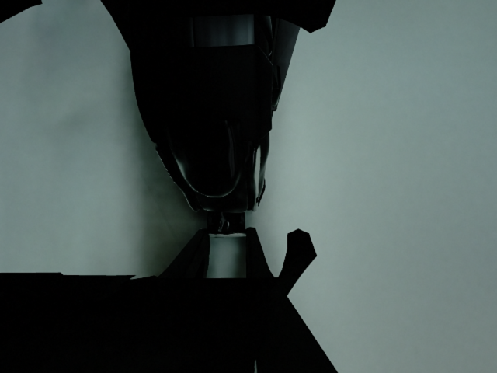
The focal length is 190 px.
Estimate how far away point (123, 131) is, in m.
0.133
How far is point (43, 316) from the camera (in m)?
0.011
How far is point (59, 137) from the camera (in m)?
0.133
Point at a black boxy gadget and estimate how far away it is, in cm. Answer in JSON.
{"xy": [175, 65], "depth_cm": 5.1}
